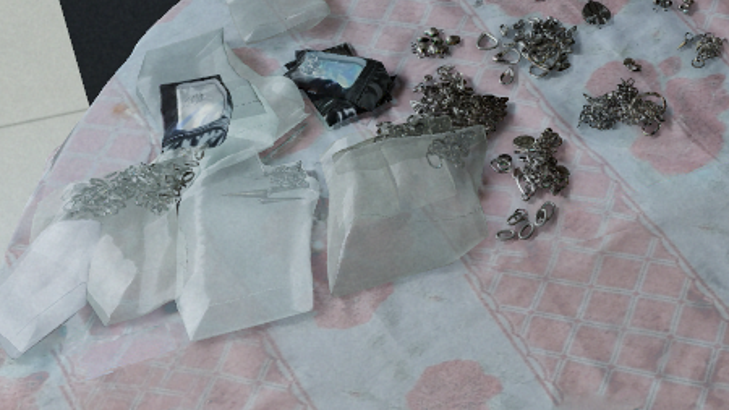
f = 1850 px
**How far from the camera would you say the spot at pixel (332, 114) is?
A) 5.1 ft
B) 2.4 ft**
A) 5.1 ft

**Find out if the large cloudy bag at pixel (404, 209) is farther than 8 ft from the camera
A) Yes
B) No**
B) No

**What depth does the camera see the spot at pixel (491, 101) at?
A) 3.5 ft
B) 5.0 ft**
B) 5.0 ft

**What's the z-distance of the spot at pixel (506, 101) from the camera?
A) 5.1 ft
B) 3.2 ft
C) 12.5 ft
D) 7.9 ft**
A) 5.1 ft

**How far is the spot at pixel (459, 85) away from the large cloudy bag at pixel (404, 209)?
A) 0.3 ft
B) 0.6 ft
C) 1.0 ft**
B) 0.6 ft

